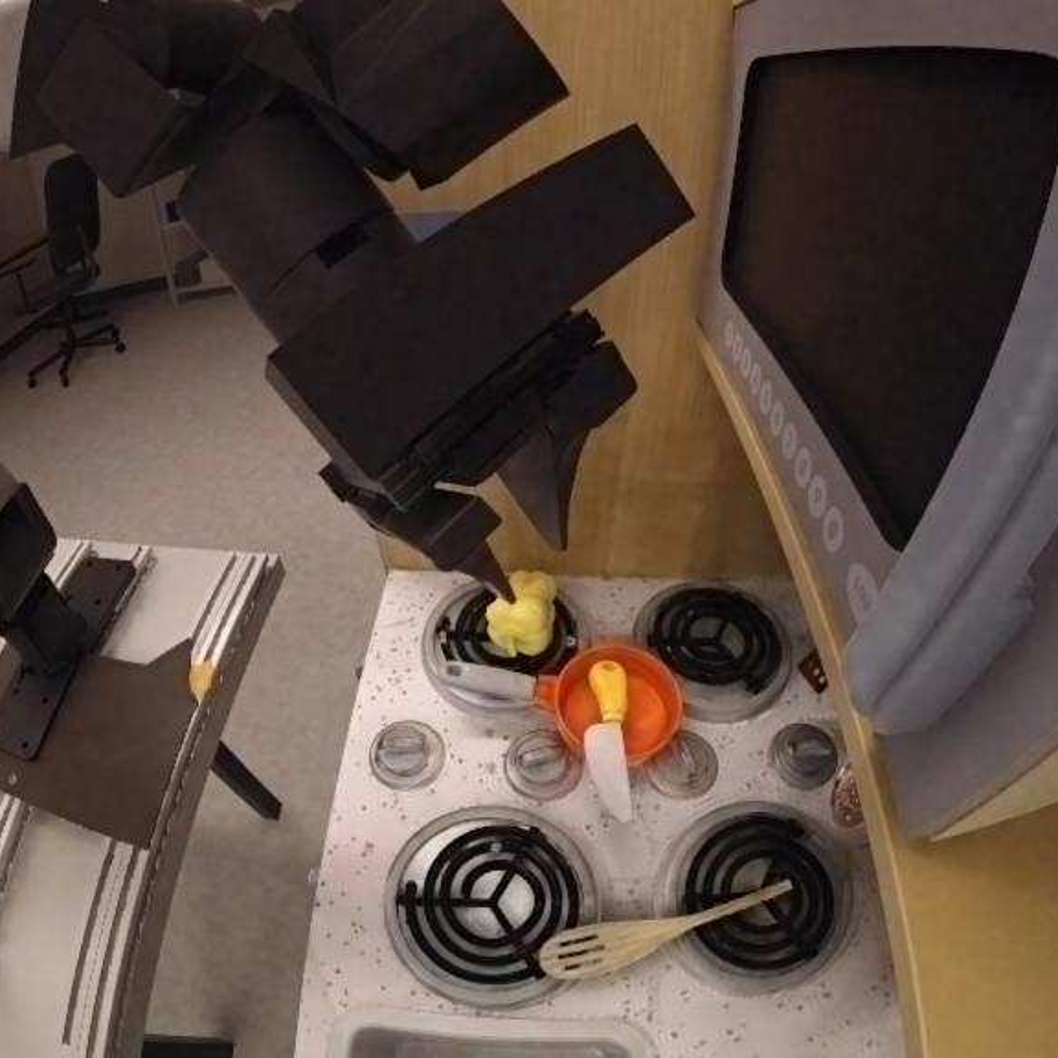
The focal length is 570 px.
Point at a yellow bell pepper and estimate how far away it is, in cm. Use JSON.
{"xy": [533, 634], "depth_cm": 39.2}
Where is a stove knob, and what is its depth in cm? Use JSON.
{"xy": [678, 754], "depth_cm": 35.8}
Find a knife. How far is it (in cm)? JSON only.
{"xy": [612, 754], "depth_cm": 34.1}
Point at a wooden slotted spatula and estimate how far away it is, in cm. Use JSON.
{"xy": [627, 950], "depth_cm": 26.0}
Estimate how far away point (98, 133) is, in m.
0.093
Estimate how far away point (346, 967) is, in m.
0.257
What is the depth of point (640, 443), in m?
0.403
